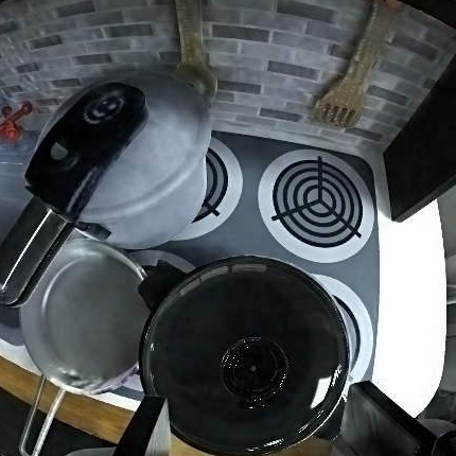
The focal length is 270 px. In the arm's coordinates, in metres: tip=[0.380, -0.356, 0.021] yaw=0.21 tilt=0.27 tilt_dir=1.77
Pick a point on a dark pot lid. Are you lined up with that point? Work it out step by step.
Dark pot lid: at (224, 363)
Spot straight below the gripper: (249, 391)
Offset right in the picture ≈ -0.011 m
Offset up in the picture ≈ 0.015 m
Picture right, in the arm's axes = (cos(yaw), sin(yaw)) = (cos(0.21), sin(0.21)) = (0.978, 0.208)
Picture up, in the arm's axes = (-sin(yaw), cos(yaw)) = (-0.208, 0.978)
Move = offset right × picture right + offset up × picture up = -0.011 × (0.978, 0.208) + 0.015 × (-0.208, 0.978) = (-0.014, 0.012) m
New position = tip + move = (0.380, -0.356) + (-0.014, 0.012) = (0.366, -0.344) m
Distance to move = √((-0.014)² + 0.012²) = 0.018 m
Lined up (within 0.02 m)? 0.018 < 0.02, so yes
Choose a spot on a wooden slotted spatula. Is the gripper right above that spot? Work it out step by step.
Wooden slotted spatula: at (344, 108)
Spot straight below the gripper: (249, 391)
Offset right in the picture ≈ 0.099 m
Offset up in the picture ≈ 0.204 m
Picture right, in the arm's axes = (cos(yaw), sin(yaw)) = (cos(0.21), sin(0.21)) = (0.978, 0.208)
Picture up, in the arm's axes = (-sin(yaw), cos(yaw)) = (-0.208, 0.978)
Move = offset right × picture right + offset up × picture up = 0.099 × (0.978, 0.208) + 0.204 × (-0.208, 0.978) = (0.054, 0.220) m
New position = tip + move = (0.380, -0.356) + (0.054, 0.220) = (0.434, -0.136) m
Distance to move = √(0.054² + 0.220²) = 0.227 m
Lined up (within 0.02 m)? 0.227 ≥ 0.02, so no
